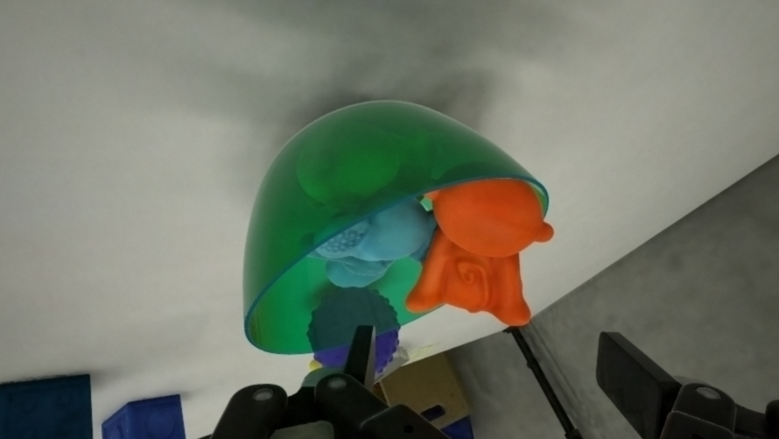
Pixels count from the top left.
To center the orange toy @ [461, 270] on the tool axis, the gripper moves 0.003 m left and 0.018 m up.
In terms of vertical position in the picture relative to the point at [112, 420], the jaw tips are further up.
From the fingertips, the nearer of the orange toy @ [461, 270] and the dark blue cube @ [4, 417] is the orange toy.
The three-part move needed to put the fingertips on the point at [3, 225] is 0.204 m left, 0.044 m up and 0.008 m forward.
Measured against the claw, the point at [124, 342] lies left.
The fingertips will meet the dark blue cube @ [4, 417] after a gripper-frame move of 0.295 m left, 0.098 m down and 0.076 m forward.
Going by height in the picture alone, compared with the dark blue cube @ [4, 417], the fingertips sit higher.
